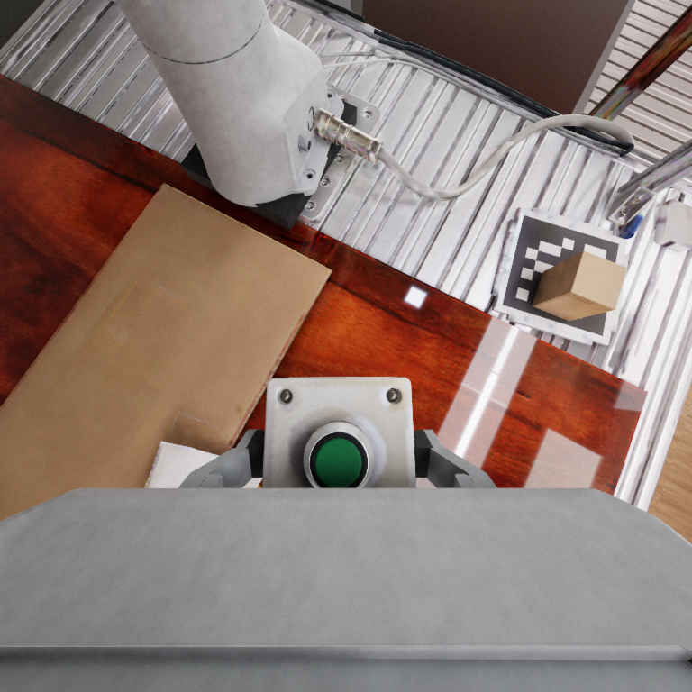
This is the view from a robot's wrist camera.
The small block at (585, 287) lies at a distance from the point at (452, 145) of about 309 mm.
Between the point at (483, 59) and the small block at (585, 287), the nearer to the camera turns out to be the small block at (585, 287).
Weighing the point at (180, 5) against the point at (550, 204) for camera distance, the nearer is the point at (180, 5).
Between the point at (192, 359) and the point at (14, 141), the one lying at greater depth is the point at (14, 141).
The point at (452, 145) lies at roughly 397 mm from the camera.
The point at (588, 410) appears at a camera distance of 332 mm.
